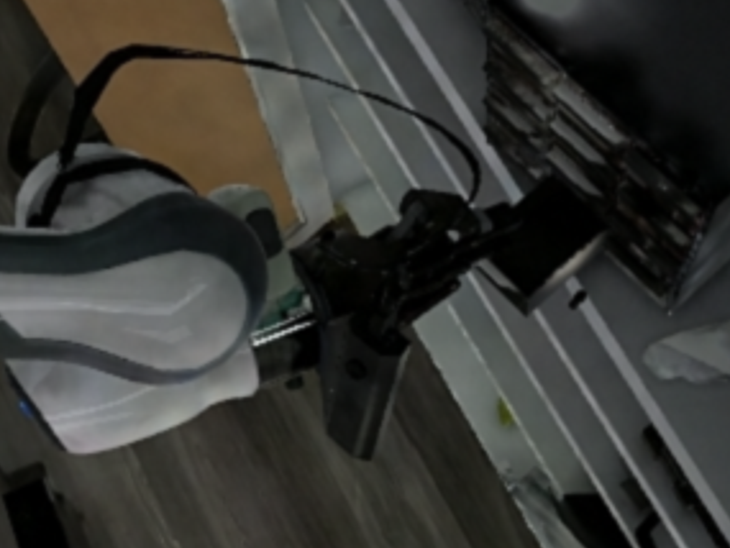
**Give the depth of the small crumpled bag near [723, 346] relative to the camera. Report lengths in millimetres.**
862 mm

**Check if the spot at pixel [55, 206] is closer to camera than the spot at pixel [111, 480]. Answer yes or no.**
yes

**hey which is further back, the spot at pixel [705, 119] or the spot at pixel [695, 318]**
the spot at pixel [695, 318]

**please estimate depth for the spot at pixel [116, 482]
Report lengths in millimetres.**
2063 mm

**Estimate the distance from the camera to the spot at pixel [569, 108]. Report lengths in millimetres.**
765 mm

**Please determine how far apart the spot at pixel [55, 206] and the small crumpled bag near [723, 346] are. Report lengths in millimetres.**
525 mm

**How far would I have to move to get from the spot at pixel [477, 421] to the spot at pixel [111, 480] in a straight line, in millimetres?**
693 mm

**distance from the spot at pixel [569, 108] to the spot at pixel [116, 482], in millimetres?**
1514 mm

